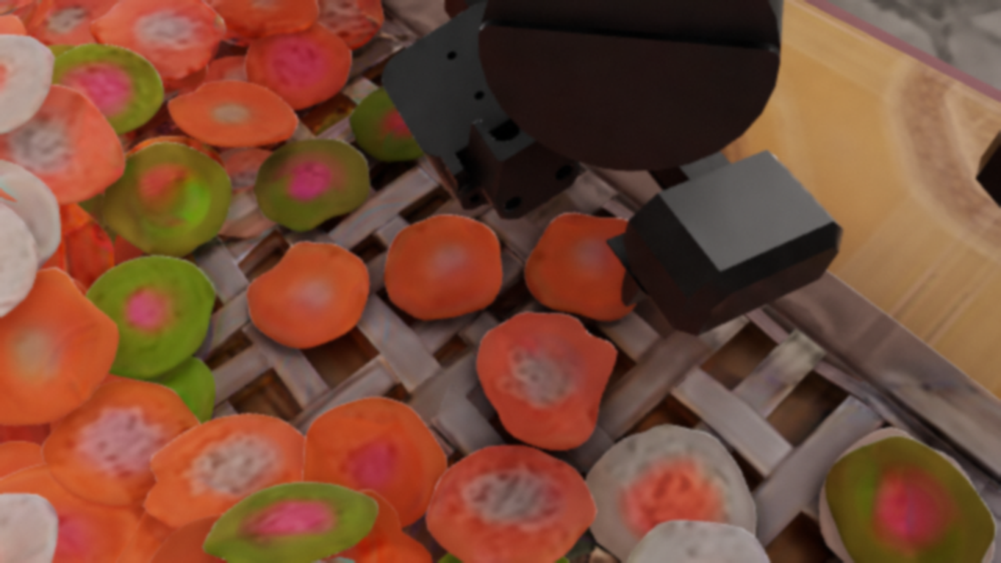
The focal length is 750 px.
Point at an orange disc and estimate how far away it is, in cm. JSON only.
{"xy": [226, 107], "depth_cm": 42.3}
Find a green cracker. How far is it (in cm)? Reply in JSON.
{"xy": [889, 499], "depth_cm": 30.3}
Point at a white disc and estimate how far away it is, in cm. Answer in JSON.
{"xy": [712, 493], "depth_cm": 31.6}
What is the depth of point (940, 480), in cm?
30.5
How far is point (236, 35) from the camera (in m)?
0.469
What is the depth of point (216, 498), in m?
0.314
